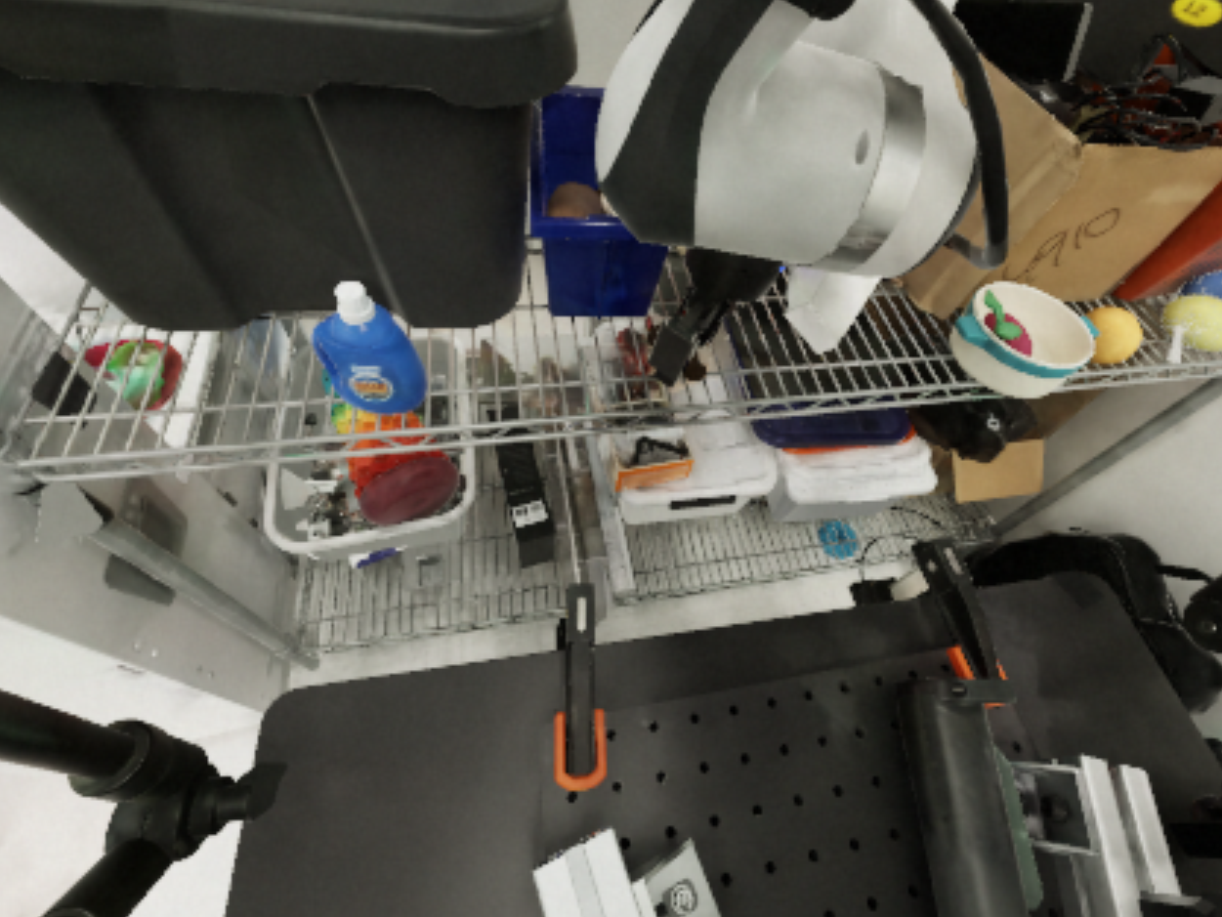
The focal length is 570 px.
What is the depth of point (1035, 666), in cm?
40.9
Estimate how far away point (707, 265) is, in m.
0.423
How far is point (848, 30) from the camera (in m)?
0.273
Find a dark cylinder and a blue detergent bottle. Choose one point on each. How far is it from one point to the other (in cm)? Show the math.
Dark cylinder: pixel (959, 842), depth ≈ 29.7 cm
Blue detergent bottle: pixel (379, 350), depth ≈ 43.0 cm
Offset across the image ≈ 45.3 cm
Depth offset = 43.0 - 29.7 = 13.3 cm
Distance = √(offset across the image² + depth offset²) = √(45.3² + 13.3²) = 47.2 cm
